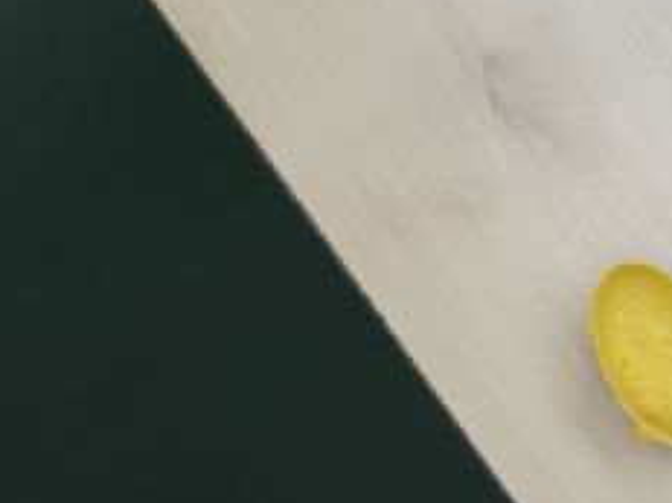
The spot at (245,91) has a depth from the camera of 2.9 meters.
The Euclidean distance from the yellow soap dish at (647,341) to the spot at (245,91) measures 0.3 meters.
The depth of the yellow soap dish at (647,341) is 2.9 meters.
The distance from the camera to the spot at (304,138) is 2.9 meters.
The camera is separated from the spot at (644,18) by 2.9 meters.
